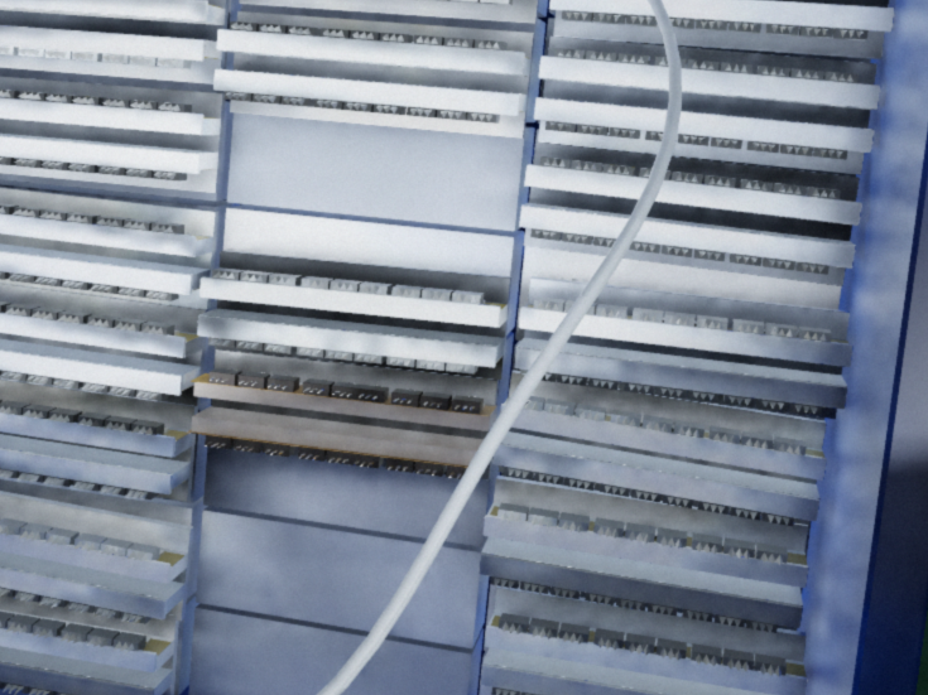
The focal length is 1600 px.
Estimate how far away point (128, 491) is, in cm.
61.3
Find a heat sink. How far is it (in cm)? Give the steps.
Position in the image: (380, 77)
Endpoints: (233, 59), (530, 85)
Apparent size = sqrt((530 - 233)^2 + (85 - 59)^2) = 298 px
Actual size ≈ 11.2 cm
Depth = focal length * actual size / apparent size = 1600 * 11.2 / 298 = 60.1 cm
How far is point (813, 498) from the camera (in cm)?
54.7
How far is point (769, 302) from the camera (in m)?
0.571
